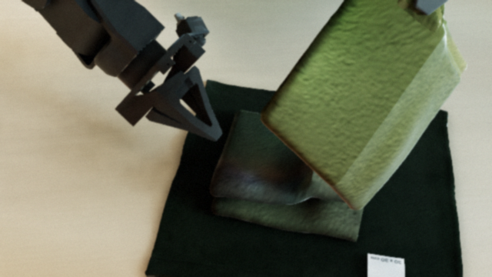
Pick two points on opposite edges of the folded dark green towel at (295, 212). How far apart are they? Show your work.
True size ≈ 15.1 cm
Endpoints: (213, 199), (360, 223)
Size in pixels = sqrt((360 - 213)^2 + (223 - 199)^2) = 149 px
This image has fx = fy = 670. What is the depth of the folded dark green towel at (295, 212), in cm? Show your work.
Distance = focal length * true size / size in pixels = 670 * 15.1 / 149 = 67.9 cm
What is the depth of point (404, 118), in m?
0.568
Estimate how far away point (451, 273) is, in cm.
66.2
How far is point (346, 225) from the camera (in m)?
0.676
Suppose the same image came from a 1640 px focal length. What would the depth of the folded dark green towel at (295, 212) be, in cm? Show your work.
Distance = focal length * true size / size in pixels = 1640 * 15.1 / 149 = 166.2 cm
